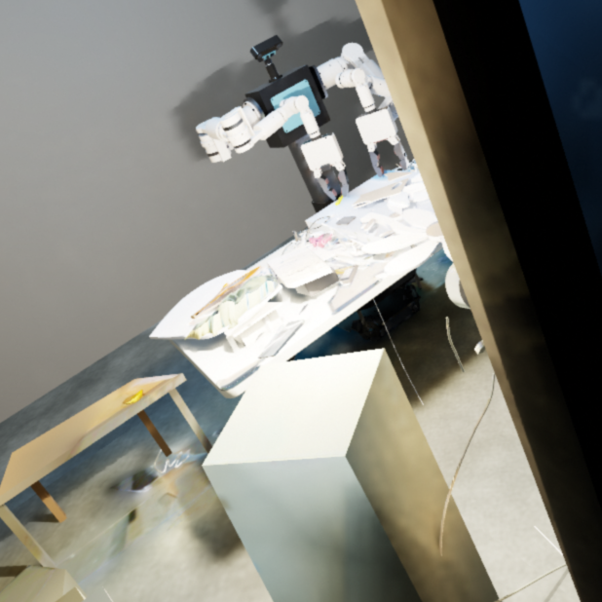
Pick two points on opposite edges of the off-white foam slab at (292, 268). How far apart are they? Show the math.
Real size ≈ 17.4 cm
Opposite edges: (276, 275), (321, 258)
Apparent size = √((321 − 276)² + (275 − 258)²) = 48 px
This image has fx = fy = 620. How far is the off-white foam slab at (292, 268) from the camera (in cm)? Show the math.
Depth = focal length × real size ÷ apparent size = 620 × 17.4 ÷ 48 = 224.8 cm
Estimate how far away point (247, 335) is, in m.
2.06
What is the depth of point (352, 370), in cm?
144.7
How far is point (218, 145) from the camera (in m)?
2.78
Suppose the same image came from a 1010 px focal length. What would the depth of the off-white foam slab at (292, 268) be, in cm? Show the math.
Depth = focal length × real size ÷ apparent size = 1010 × 17.4 ÷ 48 = 366.1 cm
